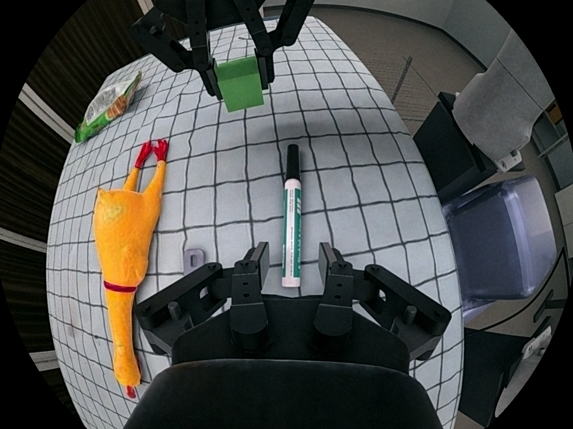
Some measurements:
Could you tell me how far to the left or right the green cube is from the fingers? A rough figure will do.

2 inches left.

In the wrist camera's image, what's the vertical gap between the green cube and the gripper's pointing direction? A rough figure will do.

6 inches up.

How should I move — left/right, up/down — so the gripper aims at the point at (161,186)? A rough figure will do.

6 inches left, then 2 inches up.

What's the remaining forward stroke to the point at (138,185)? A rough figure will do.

~3 inches.

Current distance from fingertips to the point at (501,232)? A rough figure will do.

~14 inches.

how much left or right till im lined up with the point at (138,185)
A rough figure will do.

8 inches left.

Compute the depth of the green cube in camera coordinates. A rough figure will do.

~5 inches.

